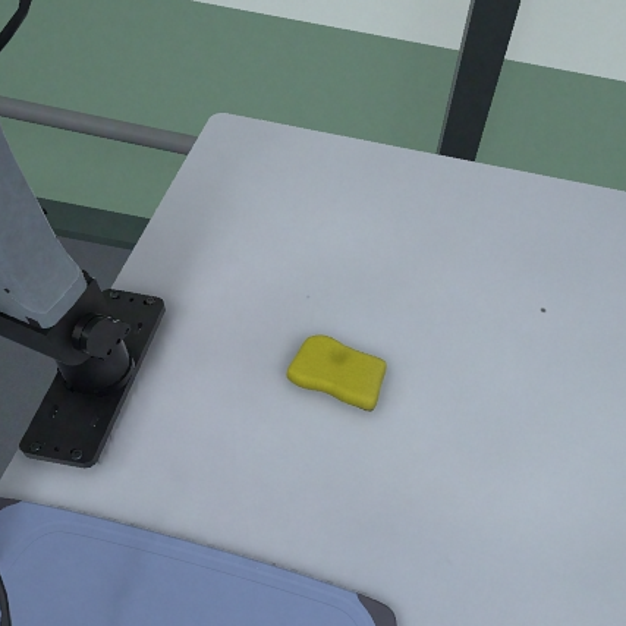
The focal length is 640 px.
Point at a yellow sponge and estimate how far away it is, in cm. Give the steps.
Position in the image: (324, 364)
Endpoints: (296, 355), (380, 385)
Size in pixels = sqrt((380 - 296)**2 + (385 - 355)**2) = 89 px
Physical size ~ 9.3 cm
Distance from the camera = focal length * physical size / size in pixels = 640 * 9.3 / 89 = 66.9 cm
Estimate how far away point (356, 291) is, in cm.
75.0
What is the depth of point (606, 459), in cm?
64.9
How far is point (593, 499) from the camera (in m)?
0.622
